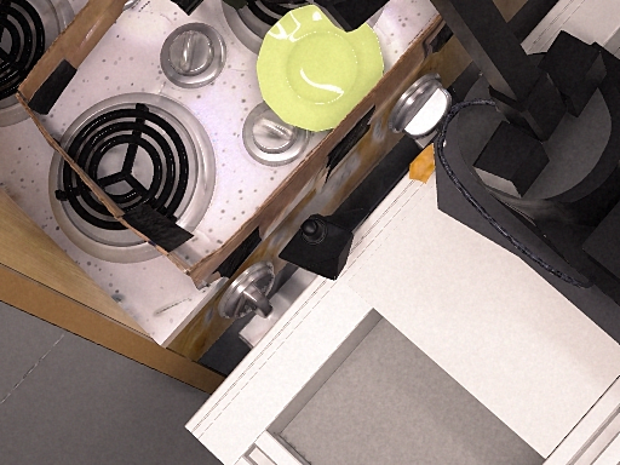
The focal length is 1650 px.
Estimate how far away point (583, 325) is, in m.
1.113
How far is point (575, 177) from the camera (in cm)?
103.3
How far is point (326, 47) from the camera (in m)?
1.200
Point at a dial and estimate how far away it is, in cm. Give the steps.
Location: (274, 127)
Edge pixels: (254, 120), (290, 146)
Span in pixels = sqrt((290 - 254)^2 + (146 - 120)^2) = 44 px
True span: about 3.3 cm
Distance = focal length * true span / span in pixels = 1650 * 3.3 / 44 = 123.8 cm
